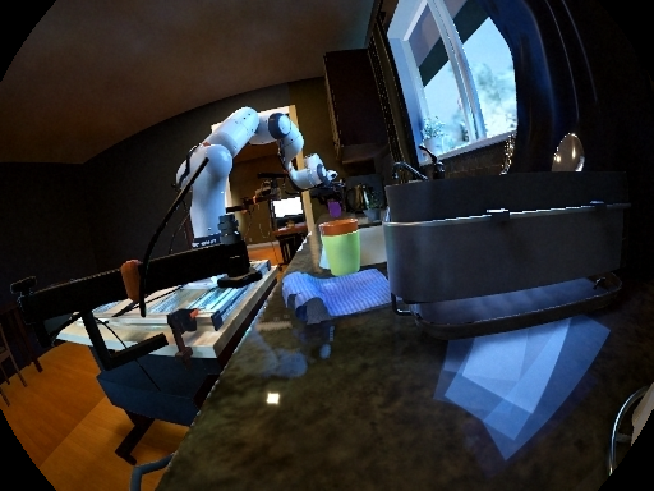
Q: Find the distance between the blue striped dish cloth near (334, 292) and the camera. Answer in centimeters. Number only.
A: 40.6
Q: Please verify whether the lens is less than 11 centimeters from the spot at pixel (551, 361). (yes/no)
A: No.
Q: In this picture, how far from the camera is the cutlery box near (482, 193) in centimeters? Number only.
A: 17.0
Q: From the camera, how far is the light green plastic cup near (339, 252) in centimeters? Number only.
A: 46.5
Q: what depth is the grey cable near (156, 464) at
Answer in centimeters. Number only.
A: 11.3
Q: How far away from the viewer does the dish rack near (447, 271) sit in centimeters? Number only.
A: 19.0
Q: Please report the distance between the lens and the metal spoon near (571, 159). Answer in centimeters. Number only.
A: 16.6
